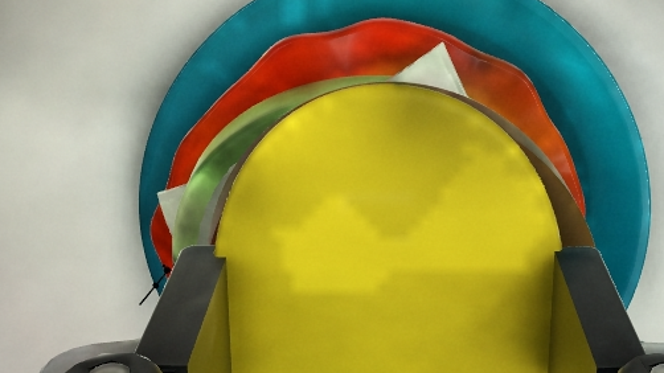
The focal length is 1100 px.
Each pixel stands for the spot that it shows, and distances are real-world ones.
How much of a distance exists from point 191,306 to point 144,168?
74 millimetres

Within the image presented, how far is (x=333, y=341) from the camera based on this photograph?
0.556ft

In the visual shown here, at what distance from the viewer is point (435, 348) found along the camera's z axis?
0.17 m

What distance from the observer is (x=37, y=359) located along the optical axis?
0.24 metres

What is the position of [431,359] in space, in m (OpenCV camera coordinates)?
(0.015, 0.027, 0.170)

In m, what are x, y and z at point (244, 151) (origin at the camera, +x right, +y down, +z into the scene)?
(-0.015, -0.006, 0.188)

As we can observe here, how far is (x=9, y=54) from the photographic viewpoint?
0.737 ft

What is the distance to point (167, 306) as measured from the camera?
0.15 m

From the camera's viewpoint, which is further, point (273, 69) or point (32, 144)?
point (32, 144)

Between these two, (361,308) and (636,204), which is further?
(636,204)

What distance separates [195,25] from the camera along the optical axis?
218 millimetres

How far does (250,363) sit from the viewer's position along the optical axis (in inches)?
6.73

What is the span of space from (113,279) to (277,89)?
6.5 centimetres

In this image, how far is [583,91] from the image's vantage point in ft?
0.66

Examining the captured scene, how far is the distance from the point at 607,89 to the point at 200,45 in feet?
0.25

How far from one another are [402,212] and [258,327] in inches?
1.13

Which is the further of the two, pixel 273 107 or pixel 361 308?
pixel 273 107
